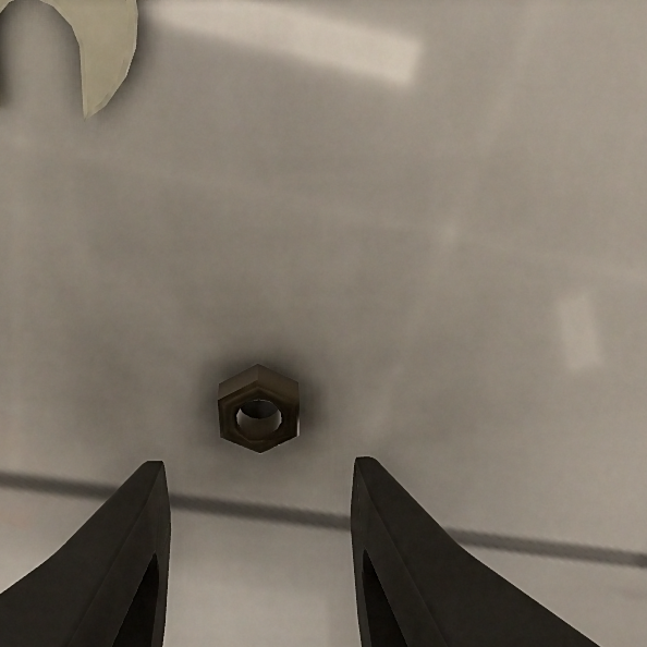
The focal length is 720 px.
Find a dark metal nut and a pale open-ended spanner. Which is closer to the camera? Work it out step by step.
Dark metal nut: pixel (259, 432), depth ≈ 11.7 cm
Pale open-ended spanner: pixel (98, 47), depth ≈ 8.4 cm
Compare the depths: 8.4 < 11.7
Closer: pale open-ended spanner
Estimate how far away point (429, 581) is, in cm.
7.4
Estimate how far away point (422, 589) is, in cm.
7.2
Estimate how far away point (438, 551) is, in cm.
8.0
